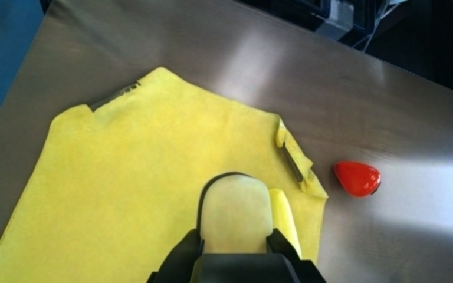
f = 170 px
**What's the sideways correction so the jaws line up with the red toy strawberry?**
0.138 m to the right

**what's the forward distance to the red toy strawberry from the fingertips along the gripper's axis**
0.089 m

